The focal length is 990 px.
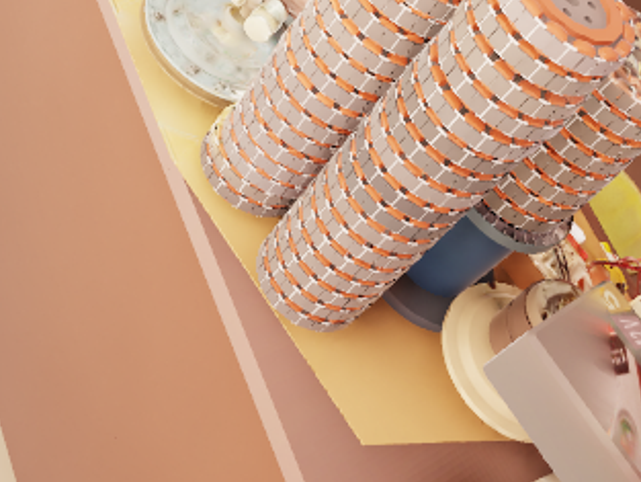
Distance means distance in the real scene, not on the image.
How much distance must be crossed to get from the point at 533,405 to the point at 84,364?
658mm

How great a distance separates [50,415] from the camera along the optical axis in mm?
1373

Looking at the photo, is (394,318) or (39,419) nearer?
(394,318)

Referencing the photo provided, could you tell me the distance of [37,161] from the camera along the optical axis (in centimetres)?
131.9

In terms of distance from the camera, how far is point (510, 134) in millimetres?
721

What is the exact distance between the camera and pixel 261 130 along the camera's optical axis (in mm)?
918

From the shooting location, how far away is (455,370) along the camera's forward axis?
971mm

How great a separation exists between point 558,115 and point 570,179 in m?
0.164

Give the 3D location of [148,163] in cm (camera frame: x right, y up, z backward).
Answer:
(-18.3, 8.4, -107.1)

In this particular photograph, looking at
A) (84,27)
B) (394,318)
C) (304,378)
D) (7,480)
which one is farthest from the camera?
(7,480)

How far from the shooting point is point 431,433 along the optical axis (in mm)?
959

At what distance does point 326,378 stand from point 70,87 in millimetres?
520

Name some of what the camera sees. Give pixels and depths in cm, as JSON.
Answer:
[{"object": "motor stator", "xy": [545, 13], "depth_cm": 66.2}]

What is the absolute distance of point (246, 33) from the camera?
3.385 feet

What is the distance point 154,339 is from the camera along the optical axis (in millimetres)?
1101

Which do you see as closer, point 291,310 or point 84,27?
point 291,310

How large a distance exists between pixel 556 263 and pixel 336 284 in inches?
13.29

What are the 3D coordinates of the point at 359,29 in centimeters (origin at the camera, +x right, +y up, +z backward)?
(3.2, 17.4, -80.9)
